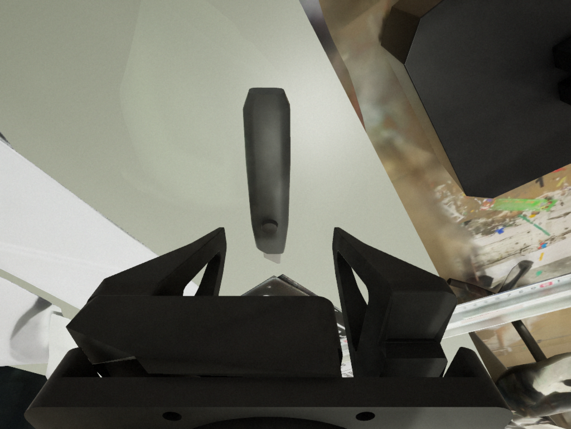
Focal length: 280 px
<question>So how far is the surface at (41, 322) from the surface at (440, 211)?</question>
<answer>1.363 m.</answer>
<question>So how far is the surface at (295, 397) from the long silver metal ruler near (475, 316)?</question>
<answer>0.300 m.</answer>
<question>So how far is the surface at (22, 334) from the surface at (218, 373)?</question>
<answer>0.399 m.</answer>
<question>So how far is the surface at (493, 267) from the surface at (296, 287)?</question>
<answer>1.706 m.</answer>
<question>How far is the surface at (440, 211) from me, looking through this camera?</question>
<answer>1.255 m.</answer>
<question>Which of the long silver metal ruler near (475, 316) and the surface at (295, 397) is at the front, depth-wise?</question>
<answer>The surface at (295, 397).</answer>
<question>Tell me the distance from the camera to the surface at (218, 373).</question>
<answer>0.060 m.</answer>
